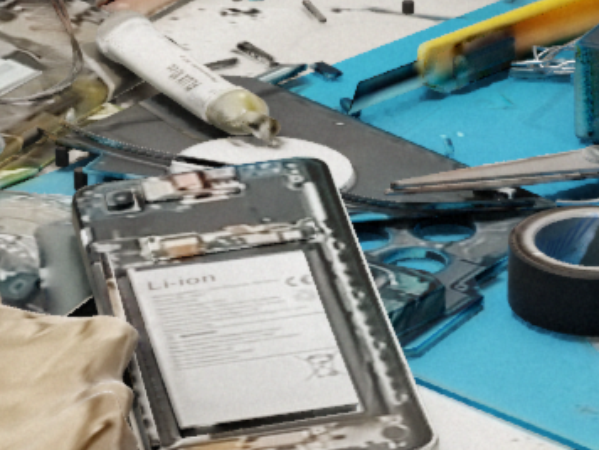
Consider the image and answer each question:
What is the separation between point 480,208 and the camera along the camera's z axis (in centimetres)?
124.3

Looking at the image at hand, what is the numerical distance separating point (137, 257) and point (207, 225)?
1.03 inches

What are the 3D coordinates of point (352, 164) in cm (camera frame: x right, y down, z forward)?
(1.7, -1.9, 127.6)

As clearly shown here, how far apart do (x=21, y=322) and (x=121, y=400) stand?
2.97 inches

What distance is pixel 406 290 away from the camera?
1175 mm

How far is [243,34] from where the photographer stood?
1408 millimetres

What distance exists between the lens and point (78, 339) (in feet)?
3.64

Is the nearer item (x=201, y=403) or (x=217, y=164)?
(x=201, y=403)

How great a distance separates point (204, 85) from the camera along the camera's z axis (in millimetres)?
1303

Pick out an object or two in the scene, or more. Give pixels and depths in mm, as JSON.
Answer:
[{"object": "opened phone", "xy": [265, 388], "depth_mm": 1109}]

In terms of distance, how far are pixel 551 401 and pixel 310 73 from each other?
0.26 meters

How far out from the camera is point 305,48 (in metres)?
1.40

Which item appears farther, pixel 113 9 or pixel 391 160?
pixel 113 9

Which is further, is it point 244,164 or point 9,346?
point 244,164

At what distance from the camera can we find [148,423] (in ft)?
3.60

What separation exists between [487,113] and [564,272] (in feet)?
0.57

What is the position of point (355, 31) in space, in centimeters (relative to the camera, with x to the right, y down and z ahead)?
(2.0, -6.7, 140.8)

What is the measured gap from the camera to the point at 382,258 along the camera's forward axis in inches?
47.92
